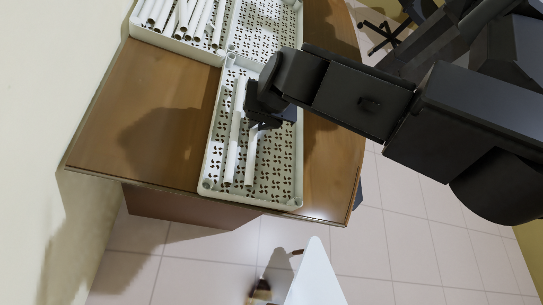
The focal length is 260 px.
Prompt: Let me know the depth of the white rod @ (252, 158). Answer in inches.
Response: 19.7 inches

Prompt: what is the distance from camera to the spot at (308, 250) minus the distance to the spot at (535, 194)
Answer in inches.
Response: 34.0 inches

Prompt: What is the distance between the white tray @ (228, 63) and the white rod @ (252, 158), measured point to point in inches?
Response: 9.5 inches

Prompt: how far away is the white tray @ (228, 63) from the camera in this shot
Answer in inches.
Response: 23.1 inches

Prompt: I need to know if the spot at (445, 73) is closer than 6.1 inches to the camera.
Response: Nope

Prompt: Could you work out the distance between the spot at (308, 250) and the spot at (445, 73) in inches?
Response: 38.3 inches

Prompt: Between the spot at (185, 38) and the spot at (507, 133), what's the distance in inches?
Response: 23.2 inches

Prompt: Please report the distance between the lens and the spot at (194, 54). Answer in inches.
Response: 22.2 inches

